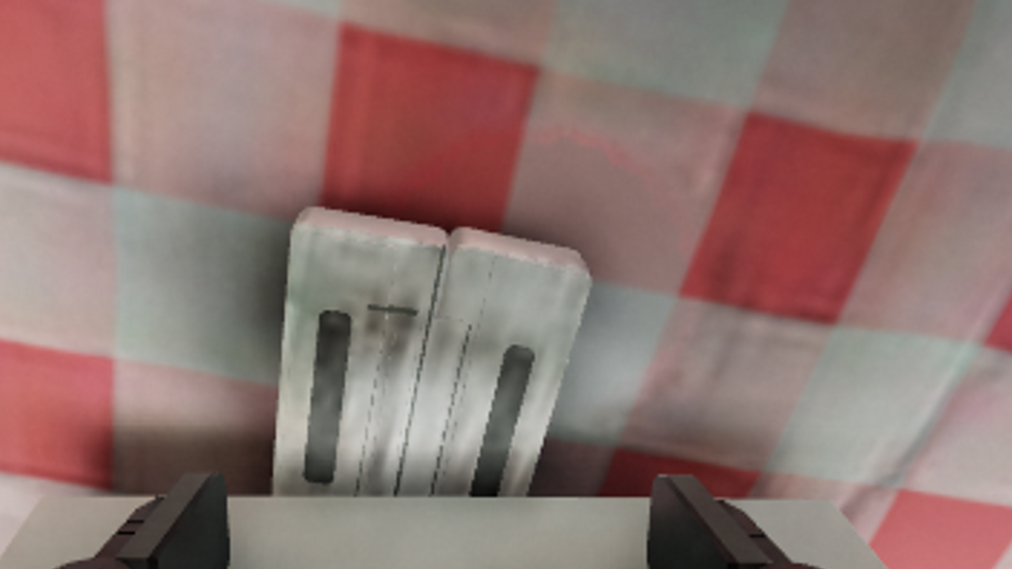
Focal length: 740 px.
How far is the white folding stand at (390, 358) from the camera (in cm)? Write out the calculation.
Actual size ≈ 6.1 cm
Edge pixels: (282, 350), (563, 372)
Size in the image = sqrt((563 - 282)^2 + (372 - 350)^2) = 282 px
Distance = focal length * actual size / size in the image = 740 * 6.1 / 282 = 16.0 cm
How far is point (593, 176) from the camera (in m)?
0.152
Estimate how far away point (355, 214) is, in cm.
15.5
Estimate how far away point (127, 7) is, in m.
0.138
